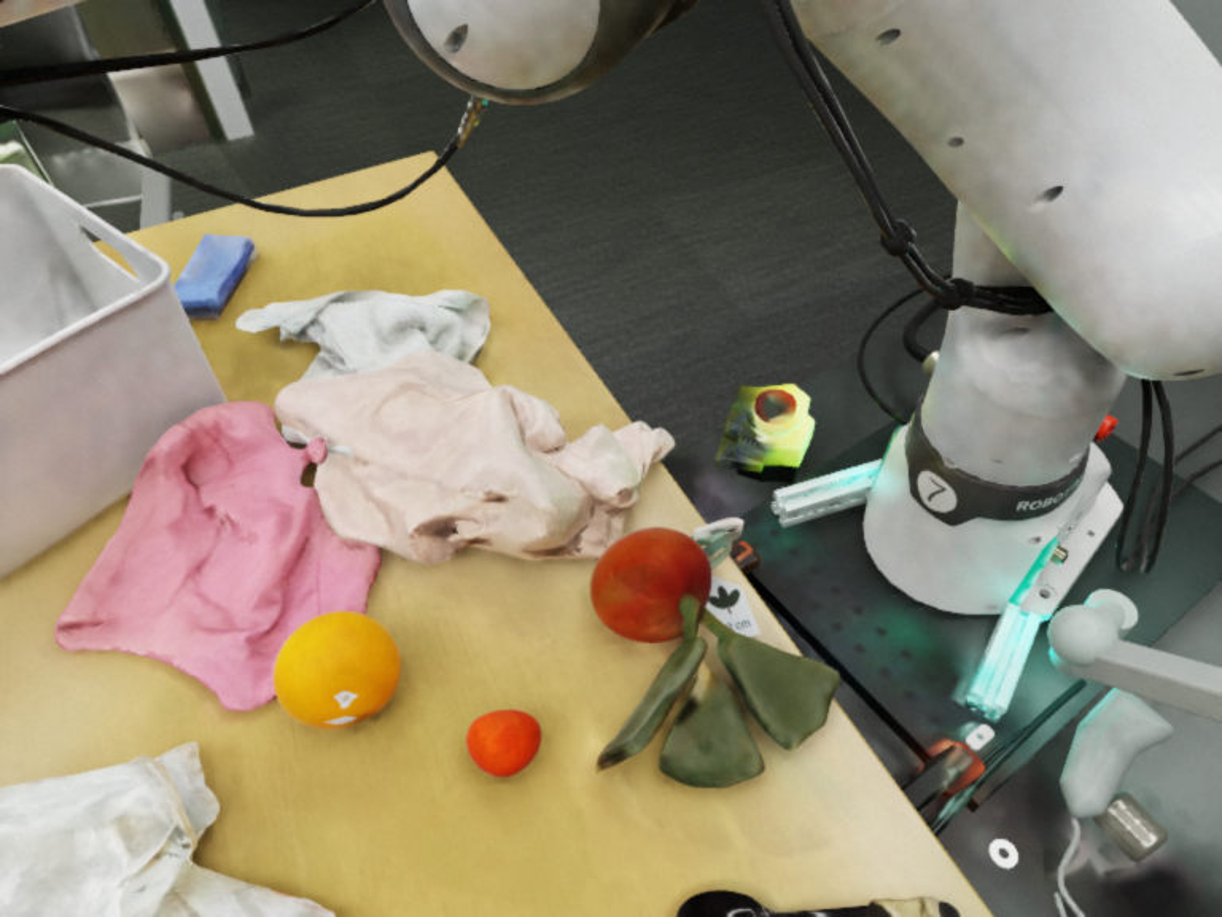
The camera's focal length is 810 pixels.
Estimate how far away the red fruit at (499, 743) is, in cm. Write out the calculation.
Real span ≈ 4.5 cm
Edge pixels: (466, 743), (540, 743)
Span in the image = 540 - 466 = 74 px
Depth = focal length × real span / span in the image = 810 × 4.5 / 74 = 49.3 cm
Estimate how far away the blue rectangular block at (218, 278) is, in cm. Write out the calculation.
Real span ≈ 5.8 cm
Edge pixels: (189, 260), (236, 289)
Span in the image = √((236 - 189)² + (289 - 260)²) = 55 px
Depth = focal length × real span / span in the image = 810 × 5.8 / 55 = 85.4 cm
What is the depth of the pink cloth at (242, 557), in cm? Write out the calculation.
Real span ≈ 18.9 cm
Edge pixels: (181, 671), (302, 449)
Span in the image = √((302 - 181)² + (671 - 449)²) = 253 px
Depth = focal length × real span / span in the image = 810 × 18.9 / 253 = 60.5 cm
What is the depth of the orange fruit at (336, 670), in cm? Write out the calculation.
Real span ≈ 7.5 cm
Edge pixels: (273, 670), (400, 670)
Span in the image = 400 - 273 = 127 px
Depth = focal length × real span / span in the image = 810 × 7.5 / 127 = 47.8 cm
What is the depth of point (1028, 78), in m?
0.334
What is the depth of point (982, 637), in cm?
63.7
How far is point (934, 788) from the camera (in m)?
0.544
